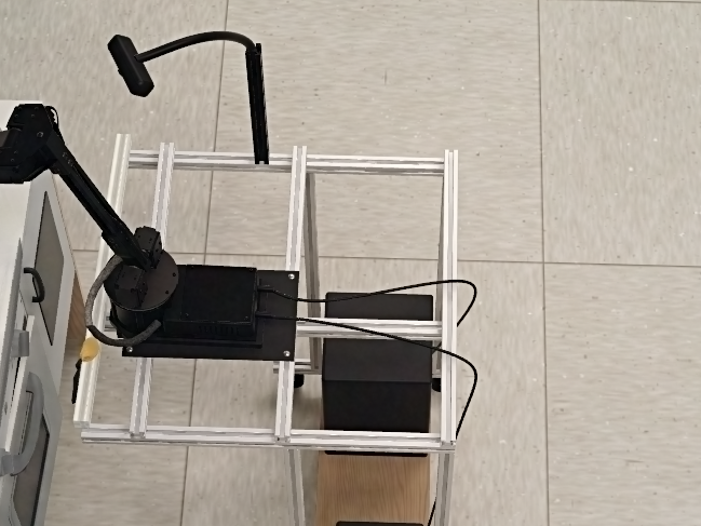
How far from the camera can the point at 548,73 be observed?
3.71m

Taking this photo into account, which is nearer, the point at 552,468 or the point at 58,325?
the point at 58,325

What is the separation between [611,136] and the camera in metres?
3.63

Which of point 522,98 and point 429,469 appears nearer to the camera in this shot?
point 429,469

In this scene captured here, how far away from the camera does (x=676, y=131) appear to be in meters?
3.64

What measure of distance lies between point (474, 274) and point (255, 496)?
1.891ft

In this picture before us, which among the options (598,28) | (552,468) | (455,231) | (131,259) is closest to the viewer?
(131,259)

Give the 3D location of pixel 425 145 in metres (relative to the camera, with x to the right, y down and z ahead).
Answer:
(0.139, -0.220, 3.626)

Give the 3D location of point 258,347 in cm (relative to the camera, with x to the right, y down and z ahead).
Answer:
(-12.2, 11.2, 258.8)

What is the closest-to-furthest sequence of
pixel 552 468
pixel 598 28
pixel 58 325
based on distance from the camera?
pixel 58 325 → pixel 552 468 → pixel 598 28

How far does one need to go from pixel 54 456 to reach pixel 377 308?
0.55 meters

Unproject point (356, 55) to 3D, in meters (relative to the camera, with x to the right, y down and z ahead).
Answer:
(0.012, -0.400, 3.738)

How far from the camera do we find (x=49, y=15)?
3796 millimetres

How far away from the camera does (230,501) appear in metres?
3.25

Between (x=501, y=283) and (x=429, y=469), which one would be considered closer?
(x=429, y=469)

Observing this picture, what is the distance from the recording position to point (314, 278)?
3038 millimetres

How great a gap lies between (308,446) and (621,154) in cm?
127.5

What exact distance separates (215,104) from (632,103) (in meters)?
0.79

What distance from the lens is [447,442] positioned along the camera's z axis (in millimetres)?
2526

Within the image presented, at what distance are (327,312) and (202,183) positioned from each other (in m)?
0.64

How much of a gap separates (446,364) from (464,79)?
1.23 metres

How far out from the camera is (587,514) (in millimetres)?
3231

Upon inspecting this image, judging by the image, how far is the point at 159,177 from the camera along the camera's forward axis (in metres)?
2.74
